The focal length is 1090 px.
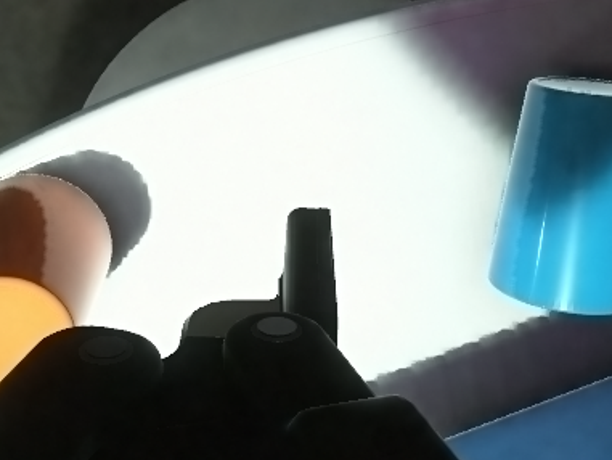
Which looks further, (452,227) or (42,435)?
(452,227)

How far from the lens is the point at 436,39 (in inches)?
10.98

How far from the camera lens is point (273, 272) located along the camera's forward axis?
0.299 metres

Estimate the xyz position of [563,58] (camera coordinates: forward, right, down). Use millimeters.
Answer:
(285, 68, -45)

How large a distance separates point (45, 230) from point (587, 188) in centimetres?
12.9

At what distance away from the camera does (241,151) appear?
285 mm

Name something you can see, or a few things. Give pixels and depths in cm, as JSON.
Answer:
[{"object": "blue cup", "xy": [564, 237], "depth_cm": 26.5}]

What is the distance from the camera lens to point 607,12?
0.281 meters

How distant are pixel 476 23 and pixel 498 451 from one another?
117mm

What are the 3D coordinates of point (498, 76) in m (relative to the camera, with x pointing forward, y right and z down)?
(0.285, 0.051, -0.040)

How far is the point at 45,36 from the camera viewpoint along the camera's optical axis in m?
1.323

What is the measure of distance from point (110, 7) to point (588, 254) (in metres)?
1.133

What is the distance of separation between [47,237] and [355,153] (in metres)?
0.084

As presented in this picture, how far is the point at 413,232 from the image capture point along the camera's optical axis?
29.9cm

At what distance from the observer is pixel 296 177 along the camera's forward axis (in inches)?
11.38

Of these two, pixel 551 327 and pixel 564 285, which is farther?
pixel 551 327

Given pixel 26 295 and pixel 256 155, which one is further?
pixel 256 155

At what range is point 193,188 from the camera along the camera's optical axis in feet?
0.942
